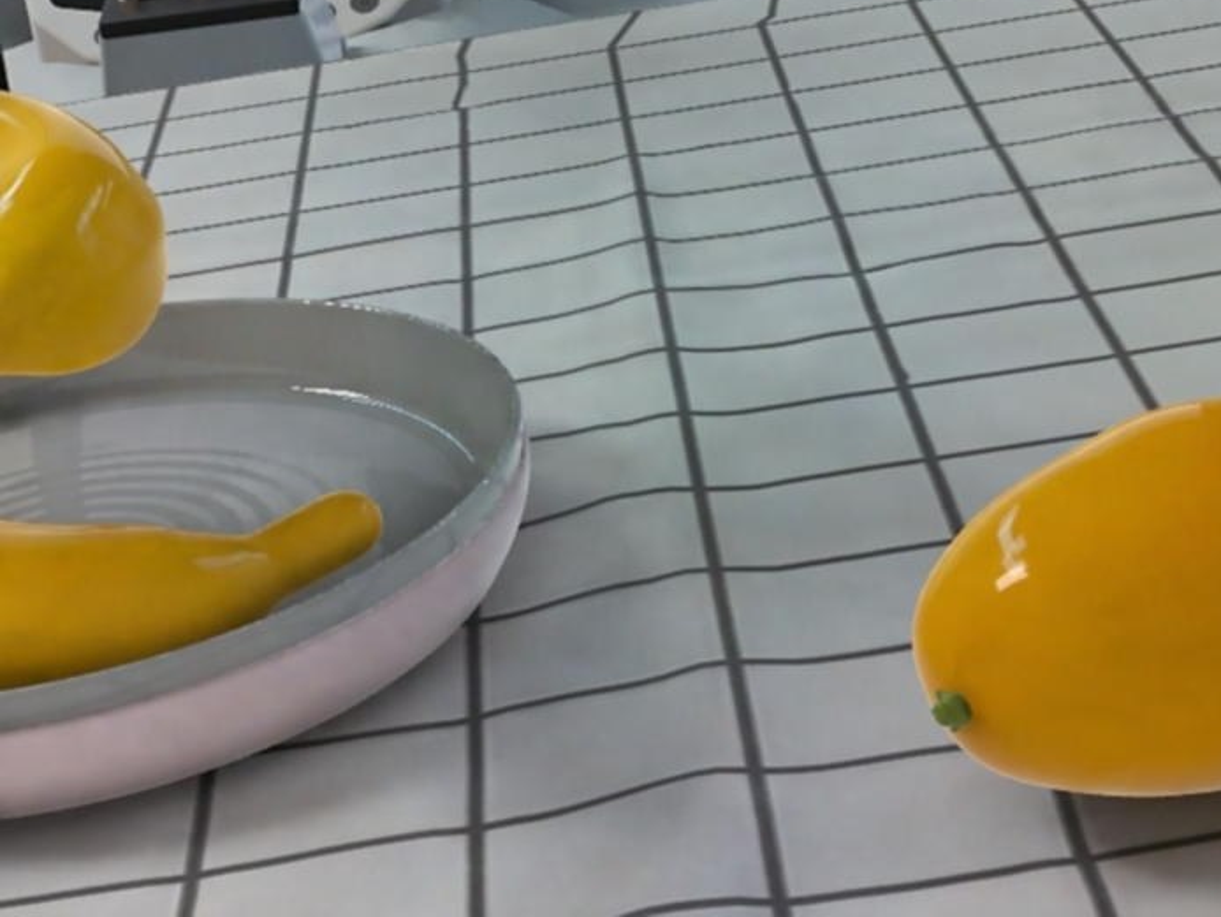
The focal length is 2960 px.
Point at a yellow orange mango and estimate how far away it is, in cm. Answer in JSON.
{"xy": [1118, 643], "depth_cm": 43.1}
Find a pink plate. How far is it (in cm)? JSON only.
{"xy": [402, 638], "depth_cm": 53.2}
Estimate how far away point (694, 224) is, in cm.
75.9
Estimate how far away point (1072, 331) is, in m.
0.655
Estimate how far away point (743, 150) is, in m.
0.812
